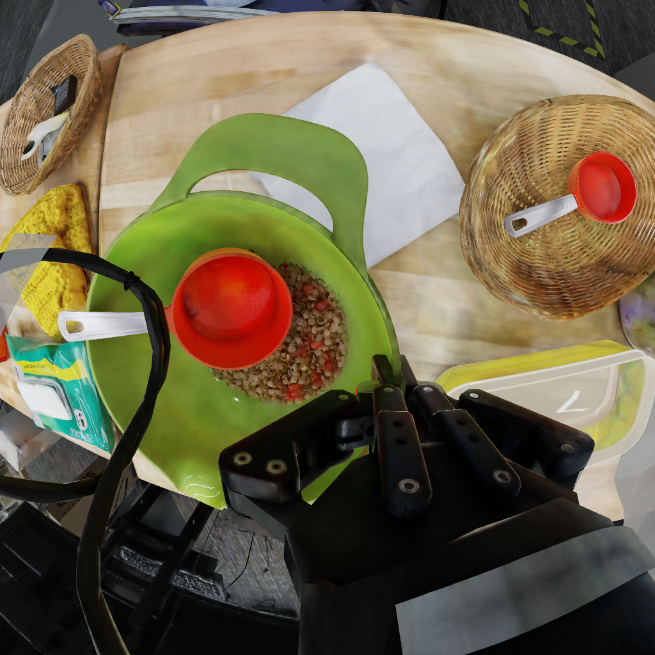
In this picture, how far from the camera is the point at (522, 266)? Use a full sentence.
The point at (522, 266) sits 22.7 centimetres from the camera.
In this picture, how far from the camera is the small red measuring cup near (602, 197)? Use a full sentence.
The small red measuring cup near (602, 197) sits 20.1 centimetres from the camera.
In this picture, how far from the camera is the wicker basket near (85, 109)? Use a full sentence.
The wicker basket near (85, 109) sits 22.4 centimetres from the camera.
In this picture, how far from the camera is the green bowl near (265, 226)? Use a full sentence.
The green bowl near (265, 226) sits 18.7 centimetres from the camera.
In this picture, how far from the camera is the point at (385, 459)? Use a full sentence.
The point at (385, 459) sits 7.9 centimetres from the camera.
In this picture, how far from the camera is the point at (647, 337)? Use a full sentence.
The point at (647, 337) sits 20.2 centimetres from the camera.
